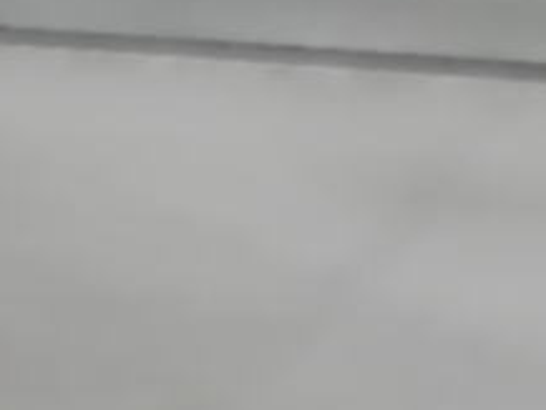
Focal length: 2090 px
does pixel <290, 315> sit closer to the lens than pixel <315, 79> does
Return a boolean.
False
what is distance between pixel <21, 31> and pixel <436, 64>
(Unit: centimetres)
6.6 cm
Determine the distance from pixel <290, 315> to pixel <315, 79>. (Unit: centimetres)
10.7 cm
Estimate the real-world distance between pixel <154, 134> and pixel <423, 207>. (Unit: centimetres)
4.8 cm
